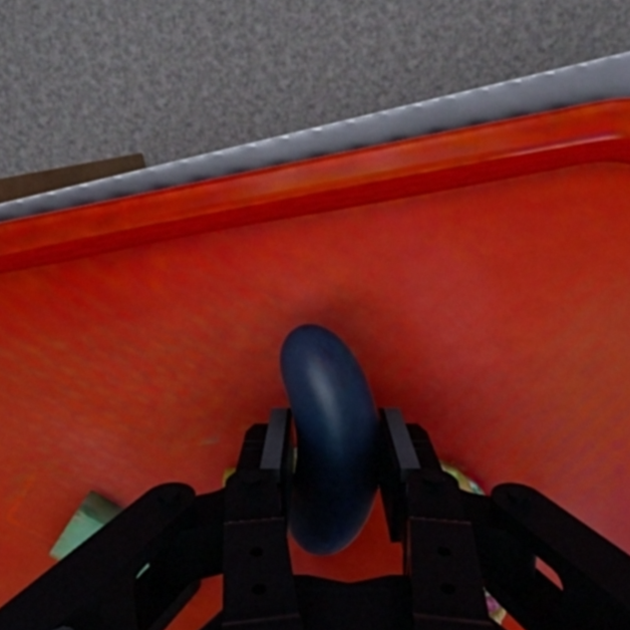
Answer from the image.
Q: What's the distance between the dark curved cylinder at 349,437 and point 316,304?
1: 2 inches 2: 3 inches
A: 2
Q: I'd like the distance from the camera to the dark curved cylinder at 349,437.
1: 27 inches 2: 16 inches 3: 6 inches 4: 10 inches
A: 3
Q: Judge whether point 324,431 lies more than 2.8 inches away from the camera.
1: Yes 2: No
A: 1
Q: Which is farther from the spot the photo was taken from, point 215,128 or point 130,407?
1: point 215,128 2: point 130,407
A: 1
